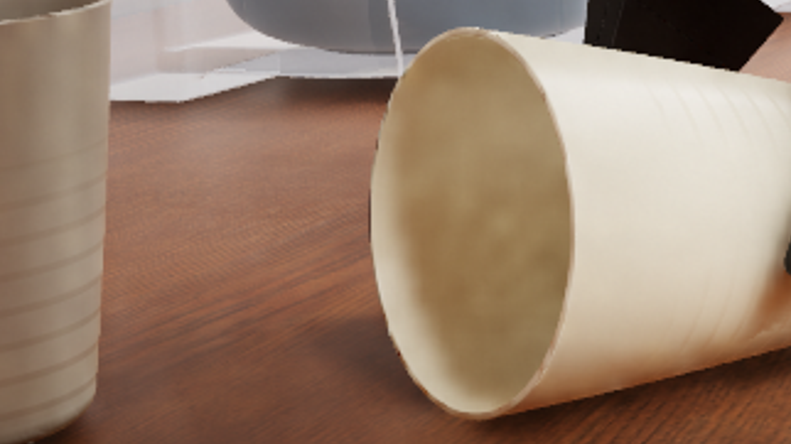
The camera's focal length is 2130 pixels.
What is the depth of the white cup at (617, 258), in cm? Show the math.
Real size ≈ 6.7 cm
Edge pixels: (579, 44), (640, 385)
Size in pixels = √((640 - 579)² + (385 - 44)²) = 346 px
Depth = focal length · real size / size in pixels = 2130 · 6.7 / 346 = 41.2 cm
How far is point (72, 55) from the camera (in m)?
0.400
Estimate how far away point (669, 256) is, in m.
0.396
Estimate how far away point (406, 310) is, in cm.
44.2
